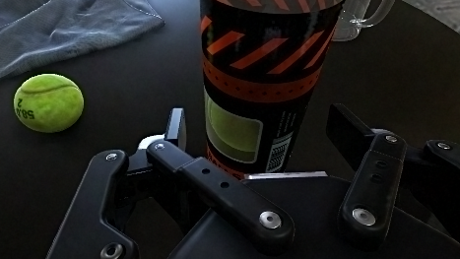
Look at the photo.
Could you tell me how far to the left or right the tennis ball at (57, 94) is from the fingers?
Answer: Left: 18.9 centimetres
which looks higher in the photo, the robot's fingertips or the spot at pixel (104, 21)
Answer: The spot at pixel (104, 21)
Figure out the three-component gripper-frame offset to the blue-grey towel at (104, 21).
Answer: Left: 21.5 centimetres, then up: 1.1 centimetres, then forward: 34.5 centimetres
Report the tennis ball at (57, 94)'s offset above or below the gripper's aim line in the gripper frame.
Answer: Down: 3.2 centimetres
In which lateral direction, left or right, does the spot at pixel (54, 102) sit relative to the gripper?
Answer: Left
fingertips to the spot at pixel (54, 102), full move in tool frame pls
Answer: Left: 19.0 centimetres, then down: 3.9 centimetres, then forward: 10.3 centimetres
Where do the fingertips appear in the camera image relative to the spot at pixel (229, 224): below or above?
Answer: Above
